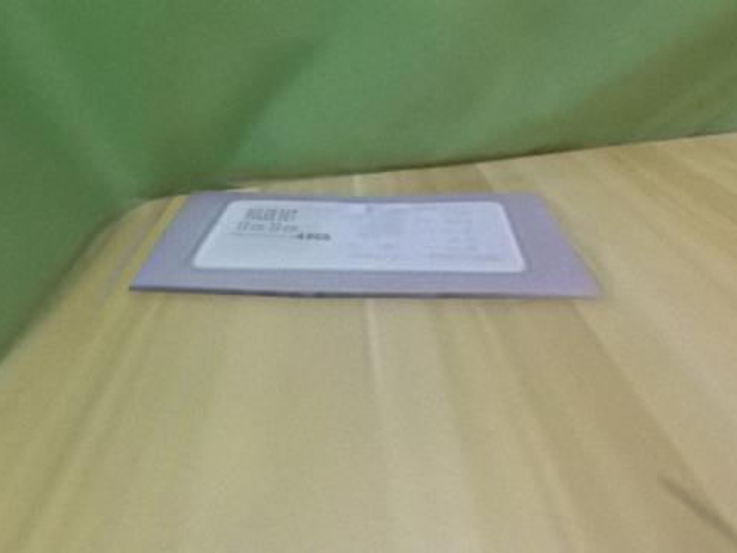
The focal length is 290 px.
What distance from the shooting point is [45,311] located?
15.4 centimetres

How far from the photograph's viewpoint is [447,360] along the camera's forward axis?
114 millimetres

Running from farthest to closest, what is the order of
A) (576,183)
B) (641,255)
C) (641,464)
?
(576,183), (641,255), (641,464)

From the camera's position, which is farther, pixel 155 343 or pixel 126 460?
pixel 155 343

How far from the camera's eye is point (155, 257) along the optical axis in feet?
0.54

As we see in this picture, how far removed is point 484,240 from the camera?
15.3cm

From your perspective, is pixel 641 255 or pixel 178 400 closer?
pixel 178 400

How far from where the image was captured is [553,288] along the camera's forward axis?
0.421 ft

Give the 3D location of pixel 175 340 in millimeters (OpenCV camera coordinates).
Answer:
(-84, 28, 134)

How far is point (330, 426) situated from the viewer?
0.337 ft

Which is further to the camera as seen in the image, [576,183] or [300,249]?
[576,183]

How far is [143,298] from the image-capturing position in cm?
15.3

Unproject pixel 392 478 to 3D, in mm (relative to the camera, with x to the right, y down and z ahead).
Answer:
(8, 64, 90)

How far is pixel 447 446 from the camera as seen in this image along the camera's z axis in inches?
3.70

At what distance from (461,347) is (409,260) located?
0.05 metres

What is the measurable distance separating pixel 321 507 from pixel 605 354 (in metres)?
0.12

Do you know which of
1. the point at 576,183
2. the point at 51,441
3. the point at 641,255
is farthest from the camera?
the point at 576,183

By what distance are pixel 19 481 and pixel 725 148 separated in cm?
43.4

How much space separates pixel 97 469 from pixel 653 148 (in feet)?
1.22

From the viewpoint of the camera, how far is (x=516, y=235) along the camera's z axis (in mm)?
153

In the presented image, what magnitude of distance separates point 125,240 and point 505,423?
9.01 inches

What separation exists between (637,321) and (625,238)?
0.06 metres

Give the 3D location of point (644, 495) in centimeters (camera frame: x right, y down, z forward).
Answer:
(8.2, 6.5, 7.9)
